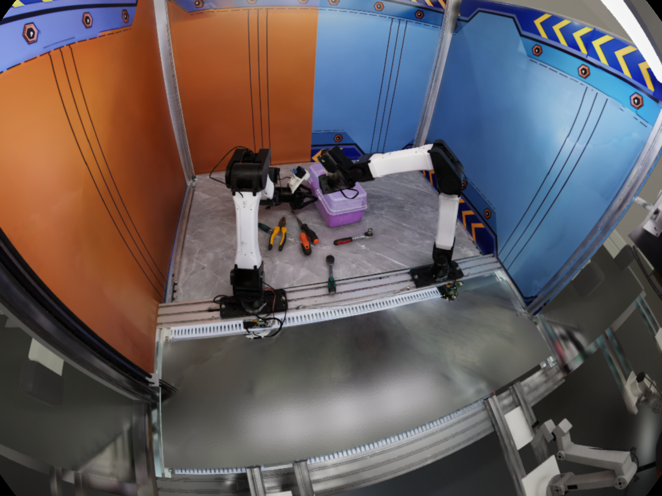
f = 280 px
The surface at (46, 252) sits 0.278 m from the camera.
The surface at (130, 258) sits 0.600 m from the camera.
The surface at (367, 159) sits 0.725 m from the camera.
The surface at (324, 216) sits 1.027 m from the camera.
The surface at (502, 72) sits 0.739 m from the camera.
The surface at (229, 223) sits 1.001 m from the camera.
